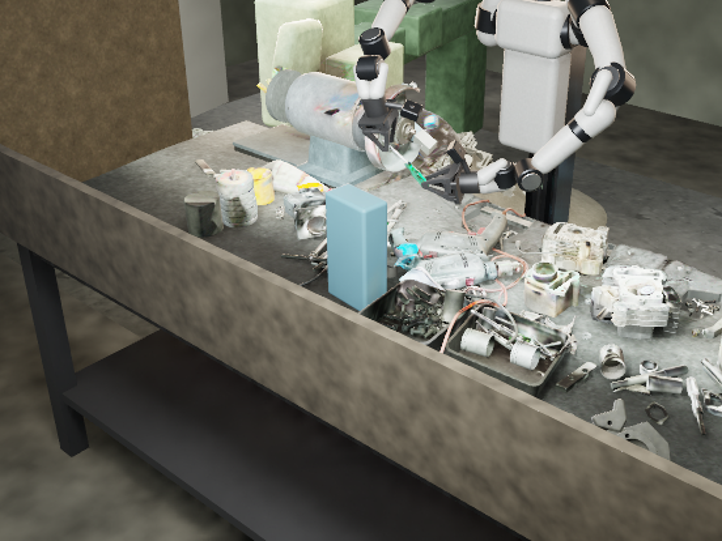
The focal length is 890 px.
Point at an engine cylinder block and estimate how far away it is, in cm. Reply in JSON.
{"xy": [550, 299], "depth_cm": 189.3}
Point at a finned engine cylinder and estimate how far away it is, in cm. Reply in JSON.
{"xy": [655, 305], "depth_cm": 177.3}
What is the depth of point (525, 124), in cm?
241.3
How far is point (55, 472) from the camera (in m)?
2.629
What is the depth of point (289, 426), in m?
2.473
